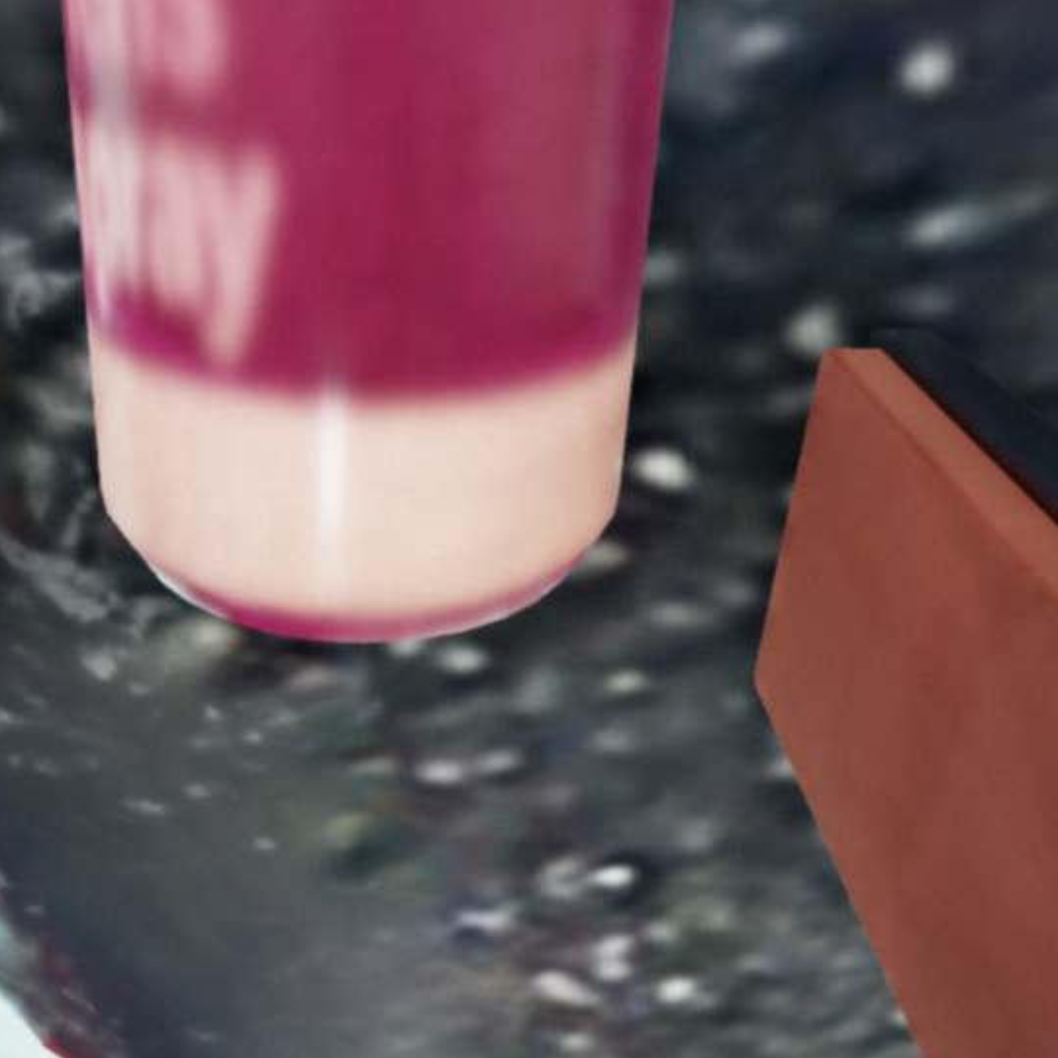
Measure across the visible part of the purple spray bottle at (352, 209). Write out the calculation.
Actual size ~ 2.8 cm
Endpoints: (78, 209), (649, 209)
Size in pixels = 649 - 78 = 571 px
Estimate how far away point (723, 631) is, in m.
0.100
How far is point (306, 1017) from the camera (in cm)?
12.1
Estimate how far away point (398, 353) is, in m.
0.056
